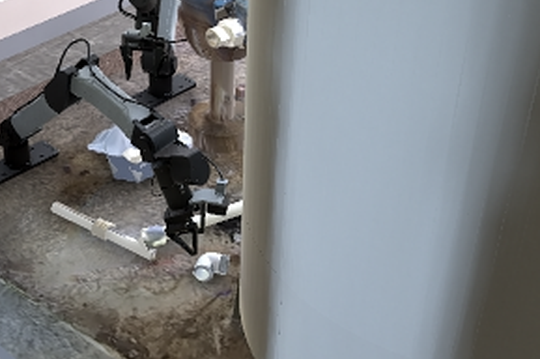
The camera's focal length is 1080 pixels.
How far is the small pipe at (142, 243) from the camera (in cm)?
238.8
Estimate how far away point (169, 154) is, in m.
2.163
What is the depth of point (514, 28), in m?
1.153
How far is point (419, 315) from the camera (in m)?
1.462
